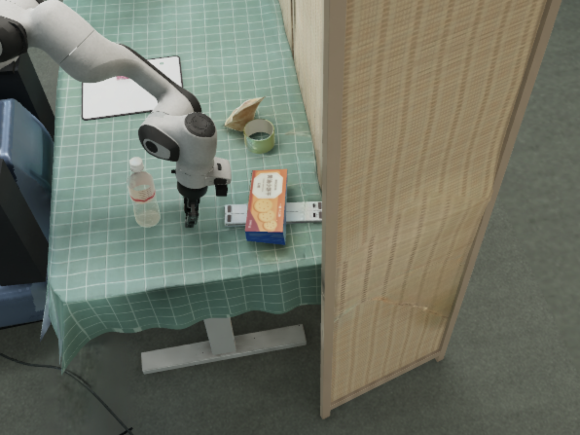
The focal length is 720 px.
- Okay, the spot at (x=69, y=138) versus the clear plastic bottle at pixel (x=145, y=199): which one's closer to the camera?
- the clear plastic bottle at pixel (x=145, y=199)
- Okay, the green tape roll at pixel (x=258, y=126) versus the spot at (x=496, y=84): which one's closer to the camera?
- the spot at (x=496, y=84)
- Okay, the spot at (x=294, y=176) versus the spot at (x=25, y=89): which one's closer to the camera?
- the spot at (x=294, y=176)
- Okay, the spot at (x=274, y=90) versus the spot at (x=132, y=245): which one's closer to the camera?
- the spot at (x=132, y=245)
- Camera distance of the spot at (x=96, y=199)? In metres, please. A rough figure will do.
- 1.9 meters
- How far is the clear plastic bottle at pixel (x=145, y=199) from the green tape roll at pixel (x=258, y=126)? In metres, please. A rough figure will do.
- 0.4 meters
